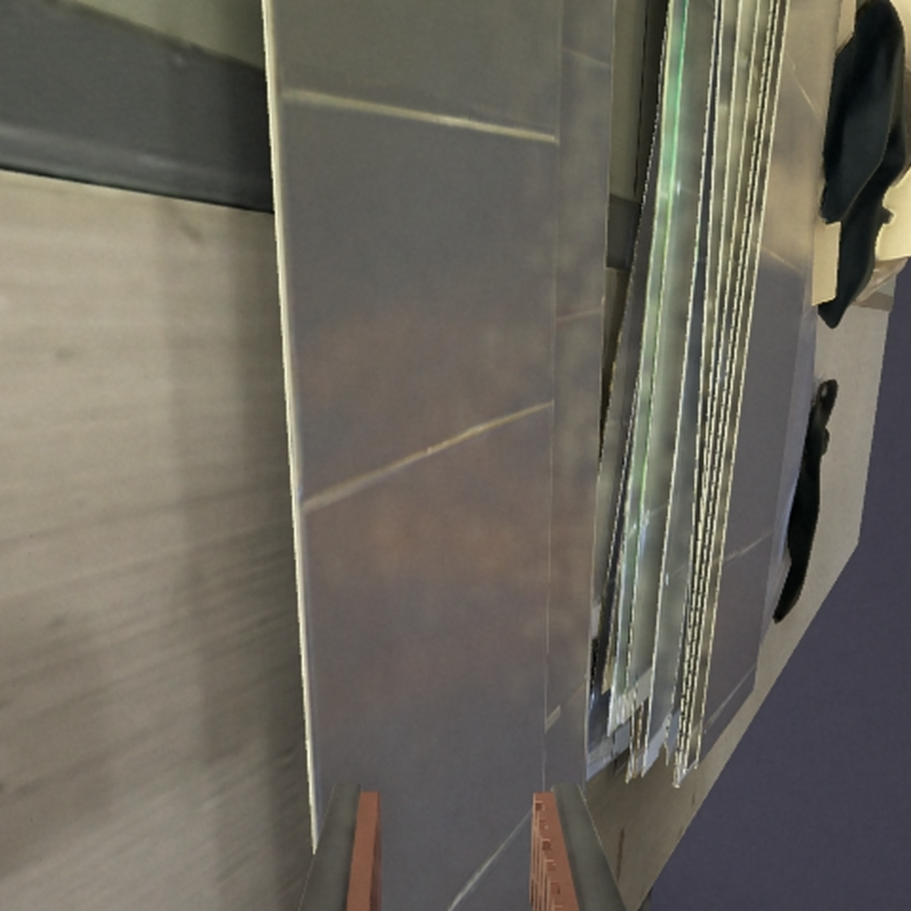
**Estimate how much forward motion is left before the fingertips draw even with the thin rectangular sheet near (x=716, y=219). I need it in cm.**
18.6 cm

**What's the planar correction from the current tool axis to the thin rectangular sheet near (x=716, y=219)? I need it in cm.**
right by 9.3 cm, up by 9.4 cm

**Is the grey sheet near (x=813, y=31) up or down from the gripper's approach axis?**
up

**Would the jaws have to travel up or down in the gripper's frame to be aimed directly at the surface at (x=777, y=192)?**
up

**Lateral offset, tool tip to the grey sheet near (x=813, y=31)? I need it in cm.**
right by 14.2 cm

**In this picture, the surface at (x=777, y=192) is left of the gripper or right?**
right

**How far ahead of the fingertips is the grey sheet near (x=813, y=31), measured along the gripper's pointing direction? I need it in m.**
0.245 m

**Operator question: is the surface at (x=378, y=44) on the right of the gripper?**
no

